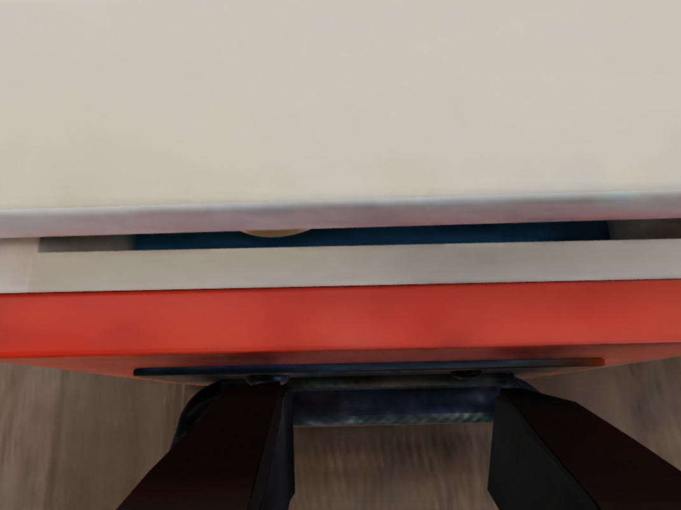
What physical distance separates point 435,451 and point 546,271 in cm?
9.3

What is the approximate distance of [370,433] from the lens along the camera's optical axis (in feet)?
0.476

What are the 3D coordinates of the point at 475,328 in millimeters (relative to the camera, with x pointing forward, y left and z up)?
(67, -19, -10)

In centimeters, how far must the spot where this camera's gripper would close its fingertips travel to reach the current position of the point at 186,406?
4.6

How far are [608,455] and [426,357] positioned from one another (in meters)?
0.028

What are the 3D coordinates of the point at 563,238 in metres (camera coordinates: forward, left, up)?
(0.099, -0.047, 0.003)

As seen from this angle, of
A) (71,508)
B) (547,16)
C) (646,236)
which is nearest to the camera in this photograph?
(547,16)

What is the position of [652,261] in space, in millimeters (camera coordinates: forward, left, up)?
(70, -46, -1)

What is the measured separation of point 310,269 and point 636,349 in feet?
0.171

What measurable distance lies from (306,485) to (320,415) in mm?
54

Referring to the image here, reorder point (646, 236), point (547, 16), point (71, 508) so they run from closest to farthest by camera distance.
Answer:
point (547, 16)
point (646, 236)
point (71, 508)

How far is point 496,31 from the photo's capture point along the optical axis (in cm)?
6.1

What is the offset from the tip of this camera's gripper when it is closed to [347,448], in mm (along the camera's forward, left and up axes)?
(55, 7, -27)

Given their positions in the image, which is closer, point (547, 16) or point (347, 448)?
point (547, 16)

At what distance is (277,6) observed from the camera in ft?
0.206

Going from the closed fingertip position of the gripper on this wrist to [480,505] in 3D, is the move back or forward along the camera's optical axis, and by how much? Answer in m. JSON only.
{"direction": "forward", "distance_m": 0.050}

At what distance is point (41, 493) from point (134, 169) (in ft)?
0.443

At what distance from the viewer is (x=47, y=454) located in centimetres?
14.5

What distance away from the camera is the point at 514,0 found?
0.205 ft

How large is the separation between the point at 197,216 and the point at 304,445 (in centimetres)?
10.8

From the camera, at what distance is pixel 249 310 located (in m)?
0.068

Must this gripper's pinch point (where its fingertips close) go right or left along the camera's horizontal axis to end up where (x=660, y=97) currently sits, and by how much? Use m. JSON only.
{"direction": "right", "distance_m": 0.030}

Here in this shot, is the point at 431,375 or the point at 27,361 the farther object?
the point at 431,375

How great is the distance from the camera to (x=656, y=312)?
6.7 centimetres

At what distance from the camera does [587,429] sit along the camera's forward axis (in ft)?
0.231

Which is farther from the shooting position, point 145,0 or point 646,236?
point 646,236

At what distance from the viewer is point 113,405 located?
0.149m
